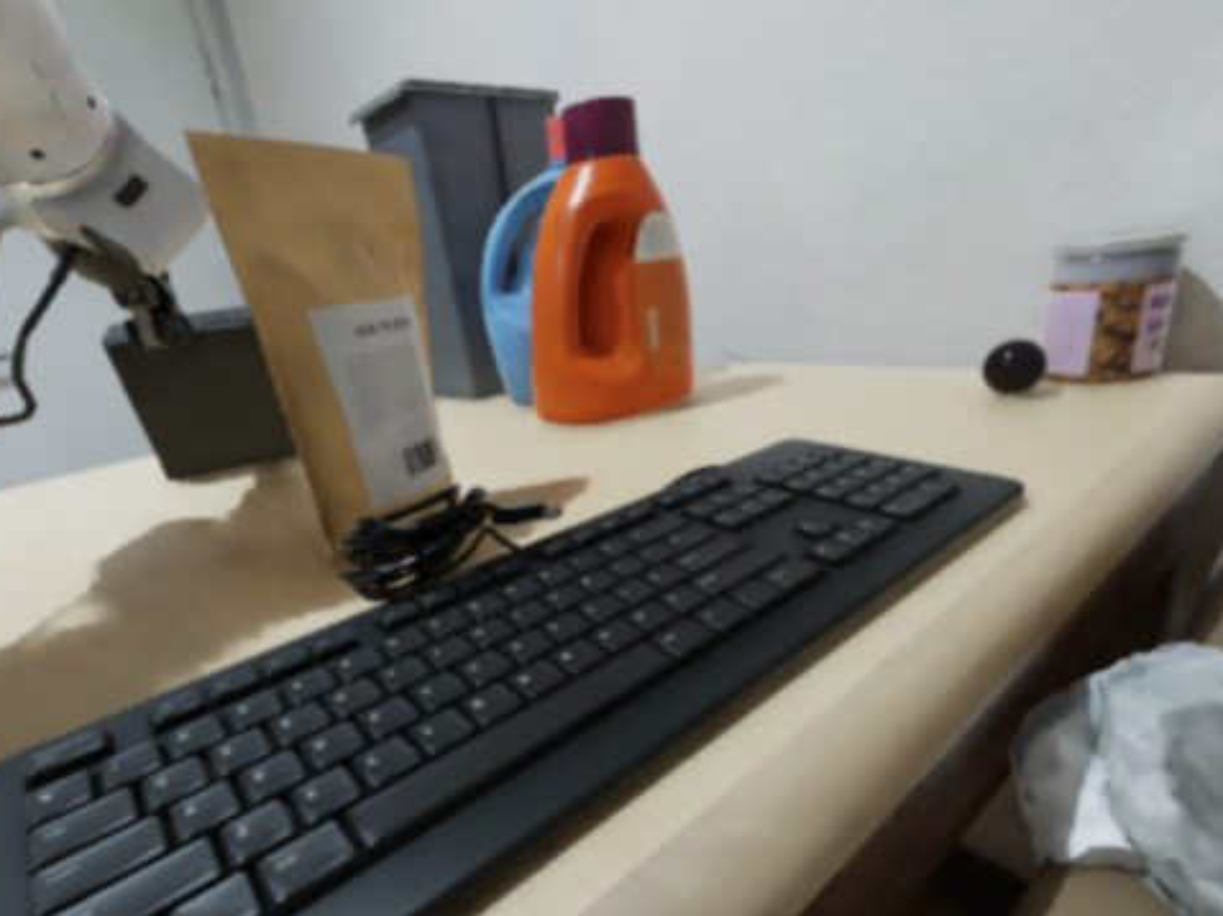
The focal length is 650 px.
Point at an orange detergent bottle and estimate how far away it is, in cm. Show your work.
Pixel: (615, 295)
Edges: (604, 156), (615, 421)
Apparent size = √((615 - 604)² + (421 - 156)²) = 265 px
Physical size ≈ 24.0 cm
Depth = focal length · physical size / apparent size = 650 · 24.0 / 265 = 58.9 cm
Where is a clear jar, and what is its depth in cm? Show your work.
Pixel: (1096, 298)
Edges: (1103, 383), (1120, 235)
Apparent size = √((1120 - 1103)² + (383 - 235)²) = 149 px
Physical size ≈ 11.4 cm
Depth = focal length · physical size / apparent size = 650 · 11.4 / 149 = 49.7 cm
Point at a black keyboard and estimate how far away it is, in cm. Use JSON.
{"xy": [175, 891], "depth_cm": 16.0}
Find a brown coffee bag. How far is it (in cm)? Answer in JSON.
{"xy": [362, 341], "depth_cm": 36.2}
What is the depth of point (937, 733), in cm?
21.7
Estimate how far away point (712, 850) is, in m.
0.172
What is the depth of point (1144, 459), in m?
0.385
